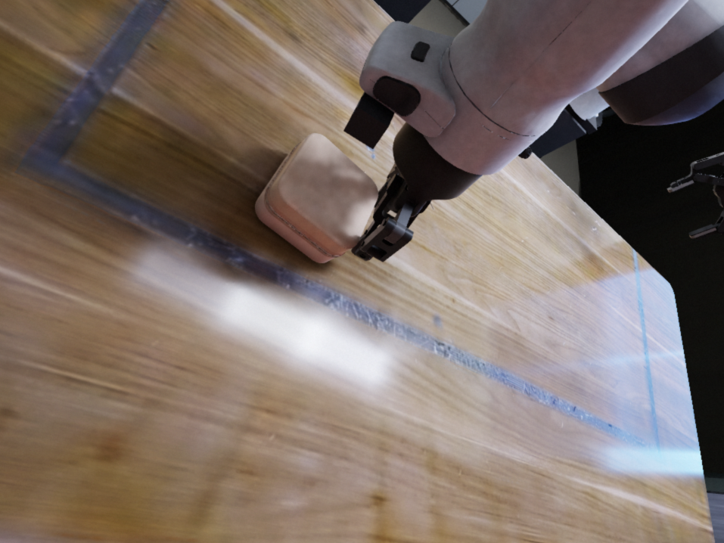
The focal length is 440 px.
The pink jewelry box at (311, 209) lies at roughly 40.6 cm from the camera.
Of the two, pixel (41, 88) and pixel (585, 0), the one nearest the camera is pixel (585, 0).
Pixel (504, 459) sits 55.1 cm from the camera.
The distance between the lens and pixel (13, 476) is 27.3 cm.
Pixel (29, 280) lies at roughly 30.5 cm from the camera.
